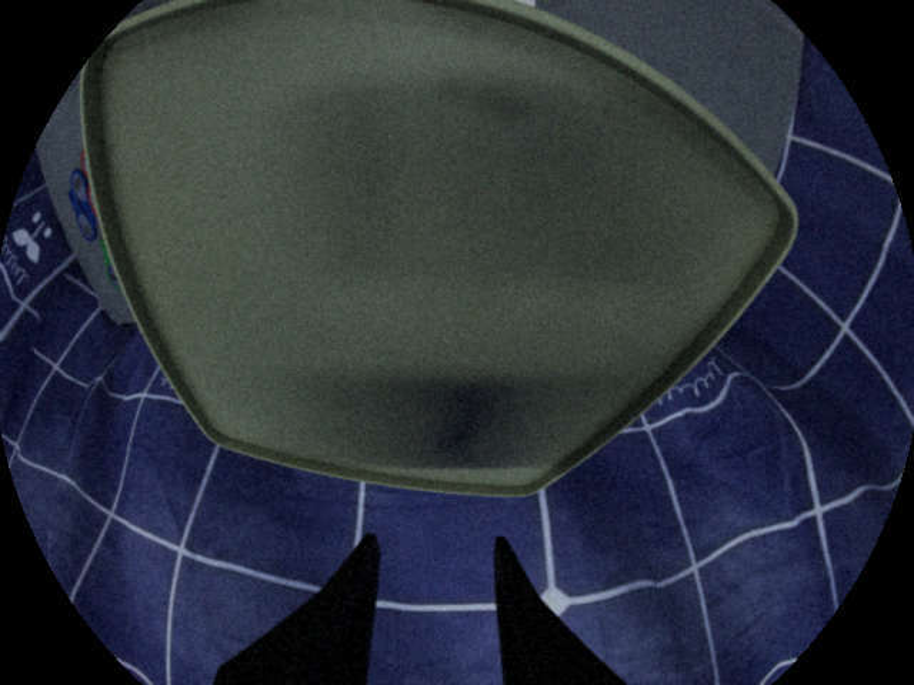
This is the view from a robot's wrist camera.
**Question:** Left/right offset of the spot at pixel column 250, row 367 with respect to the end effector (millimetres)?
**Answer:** 70 millimetres left

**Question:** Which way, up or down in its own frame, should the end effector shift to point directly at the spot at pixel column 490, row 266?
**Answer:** up

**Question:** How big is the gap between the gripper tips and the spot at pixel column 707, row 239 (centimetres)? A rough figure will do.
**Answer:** 13 centimetres

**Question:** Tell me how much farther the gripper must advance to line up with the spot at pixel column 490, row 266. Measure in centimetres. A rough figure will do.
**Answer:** 1 centimetre

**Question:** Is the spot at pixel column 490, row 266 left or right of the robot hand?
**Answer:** right

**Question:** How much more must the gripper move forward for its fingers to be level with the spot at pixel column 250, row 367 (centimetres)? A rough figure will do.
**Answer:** 3 centimetres

